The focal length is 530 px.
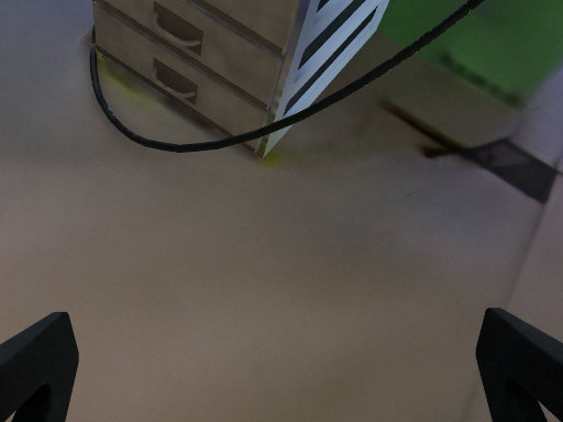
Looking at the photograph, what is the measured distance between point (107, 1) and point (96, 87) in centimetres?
6.8

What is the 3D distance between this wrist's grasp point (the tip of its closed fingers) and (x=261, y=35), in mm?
256

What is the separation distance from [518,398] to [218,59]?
31.4 cm

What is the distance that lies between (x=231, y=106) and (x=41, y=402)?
0.316 m

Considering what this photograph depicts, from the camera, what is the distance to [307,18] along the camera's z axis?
0.315 meters

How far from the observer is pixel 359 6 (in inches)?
17.24

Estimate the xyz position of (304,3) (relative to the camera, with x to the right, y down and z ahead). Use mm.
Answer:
(13, -120, 305)

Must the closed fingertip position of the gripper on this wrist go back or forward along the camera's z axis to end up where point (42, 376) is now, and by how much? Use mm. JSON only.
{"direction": "back", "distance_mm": 17}

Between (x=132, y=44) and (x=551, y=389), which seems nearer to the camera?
(x=551, y=389)

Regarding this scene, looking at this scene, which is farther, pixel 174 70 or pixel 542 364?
pixel 174 70

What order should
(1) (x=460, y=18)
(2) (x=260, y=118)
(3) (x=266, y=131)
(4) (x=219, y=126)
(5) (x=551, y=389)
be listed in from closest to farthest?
1. (5) (x=551, y=389)
2. (1) (x=460, y=18)
3. (3) (x=266, y=131)
4. (2) (x=260, y=118)
5. (4) (x=219, y=126)

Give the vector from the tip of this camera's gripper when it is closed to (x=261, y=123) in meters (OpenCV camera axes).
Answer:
(-0.014, -0.091, 0.276)

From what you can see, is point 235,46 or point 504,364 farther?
point 235,46

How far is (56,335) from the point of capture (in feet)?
0.346

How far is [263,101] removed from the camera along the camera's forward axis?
37.4cm

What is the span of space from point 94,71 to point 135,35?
5.9 centimetres

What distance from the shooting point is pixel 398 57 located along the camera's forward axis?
295mm

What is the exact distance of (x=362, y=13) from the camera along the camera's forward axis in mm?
441

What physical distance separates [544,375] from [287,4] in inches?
10.36

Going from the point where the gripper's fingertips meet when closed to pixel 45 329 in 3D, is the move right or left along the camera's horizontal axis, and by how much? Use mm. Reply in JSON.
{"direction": "left", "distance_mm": 44}

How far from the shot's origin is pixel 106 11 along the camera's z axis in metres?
0.401

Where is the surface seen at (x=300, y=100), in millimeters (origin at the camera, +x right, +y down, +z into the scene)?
(16, -93, 445)

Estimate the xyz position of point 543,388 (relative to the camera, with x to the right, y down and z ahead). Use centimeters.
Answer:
(4.5, 3.0, 9.1)

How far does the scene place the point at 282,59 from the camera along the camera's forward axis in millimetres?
340

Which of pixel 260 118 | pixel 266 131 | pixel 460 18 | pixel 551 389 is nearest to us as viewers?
pixel 551 389

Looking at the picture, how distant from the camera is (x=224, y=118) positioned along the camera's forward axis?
41.2 centimetres

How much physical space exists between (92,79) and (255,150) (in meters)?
0.146
